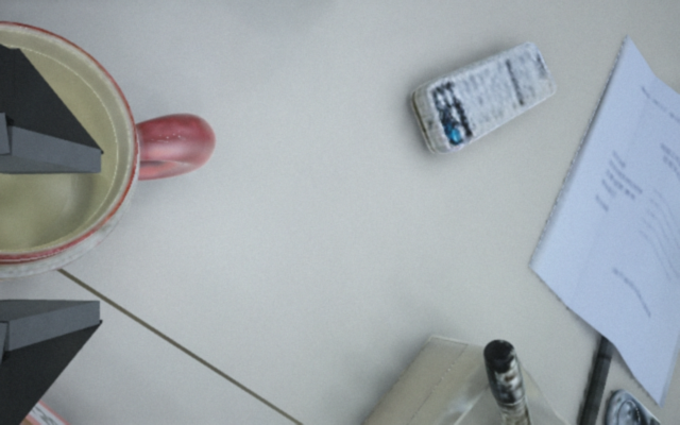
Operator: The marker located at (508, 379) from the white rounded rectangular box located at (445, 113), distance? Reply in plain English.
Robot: Taking depth into account, the marker located at (508, 379) and the white rounded rectangular box located at (445, 113) are 18.0cm apart.
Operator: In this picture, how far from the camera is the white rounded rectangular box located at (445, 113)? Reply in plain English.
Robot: The range from the camera to the white rounded rectangular box located at (445, 113) is 41.0cm.
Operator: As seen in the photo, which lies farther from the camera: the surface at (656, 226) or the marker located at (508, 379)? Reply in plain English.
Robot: Of the pair the surface at (656, 226) and the marker located at (508, 379), the one farther out is the surface at (656, 226).
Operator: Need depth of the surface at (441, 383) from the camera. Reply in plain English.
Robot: The surface at (441, 383) appears at a camera distance of 36.9cm.
